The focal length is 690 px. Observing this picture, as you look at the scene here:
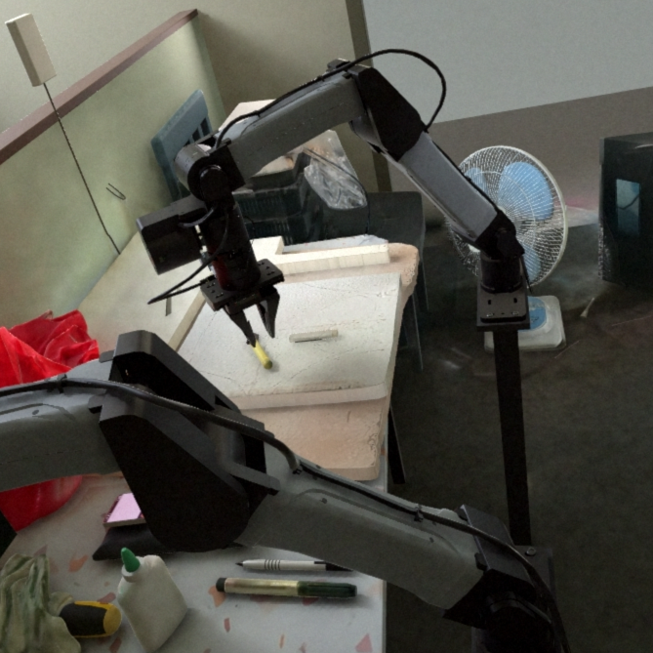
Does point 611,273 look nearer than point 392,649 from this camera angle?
No

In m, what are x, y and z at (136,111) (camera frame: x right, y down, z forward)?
(-0.474, -0.535, 1.713)

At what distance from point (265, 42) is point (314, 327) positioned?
62.57 inches

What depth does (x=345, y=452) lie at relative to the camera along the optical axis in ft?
2.827

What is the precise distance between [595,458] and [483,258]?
2.634 feet

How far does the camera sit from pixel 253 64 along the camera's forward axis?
236.3 centimetres

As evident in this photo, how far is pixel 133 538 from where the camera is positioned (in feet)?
2.660

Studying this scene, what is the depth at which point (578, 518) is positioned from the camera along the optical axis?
151.5cm

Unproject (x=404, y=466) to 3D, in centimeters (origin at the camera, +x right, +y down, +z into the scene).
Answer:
(19.9, 35.5, 175.4)

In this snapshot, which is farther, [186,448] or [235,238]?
[235,238]

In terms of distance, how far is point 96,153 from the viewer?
1485 mm

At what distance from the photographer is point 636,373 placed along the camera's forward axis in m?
1.858

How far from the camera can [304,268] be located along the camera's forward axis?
127.5 centimetres

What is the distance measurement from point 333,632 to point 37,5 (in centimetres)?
235.1

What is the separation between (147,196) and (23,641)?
3.957ft

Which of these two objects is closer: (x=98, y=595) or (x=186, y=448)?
(x=186, y=448)

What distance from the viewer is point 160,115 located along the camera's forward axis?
6.120ft
